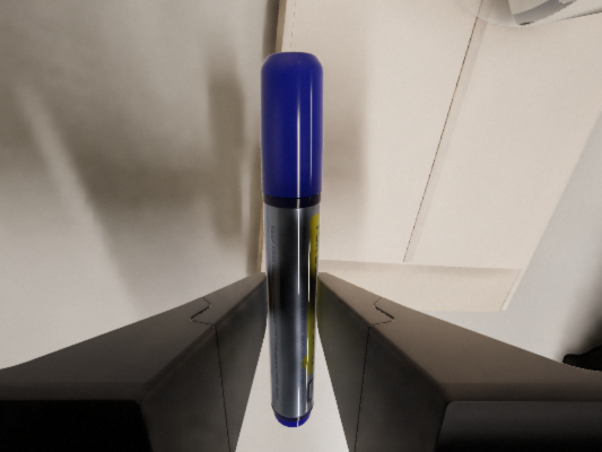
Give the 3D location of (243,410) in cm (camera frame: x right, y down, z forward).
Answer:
(-1.4, 4.4, 7.1)

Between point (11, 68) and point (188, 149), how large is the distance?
8.6 cm

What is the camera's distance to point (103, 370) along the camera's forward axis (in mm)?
34

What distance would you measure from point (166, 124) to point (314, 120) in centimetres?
11.6

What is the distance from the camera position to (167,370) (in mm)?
35

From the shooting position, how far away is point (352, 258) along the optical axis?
17.8 cm

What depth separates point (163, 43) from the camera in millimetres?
144

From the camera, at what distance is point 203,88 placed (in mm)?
155

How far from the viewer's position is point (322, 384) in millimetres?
257

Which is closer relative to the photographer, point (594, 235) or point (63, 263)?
point (63, 263)

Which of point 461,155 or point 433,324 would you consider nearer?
point 433,324

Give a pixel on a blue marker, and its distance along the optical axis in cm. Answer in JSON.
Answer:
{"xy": [295, 287], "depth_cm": 9.1}

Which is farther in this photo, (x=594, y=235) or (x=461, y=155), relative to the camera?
(x=594, y=235)

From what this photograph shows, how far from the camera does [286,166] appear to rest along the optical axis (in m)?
0.08

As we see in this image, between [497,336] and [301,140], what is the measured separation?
0.29 meters

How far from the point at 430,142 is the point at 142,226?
17.2 centimetres

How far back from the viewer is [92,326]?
198mm

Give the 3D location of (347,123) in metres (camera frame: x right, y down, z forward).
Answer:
(0.022, -0.050, 0.146)
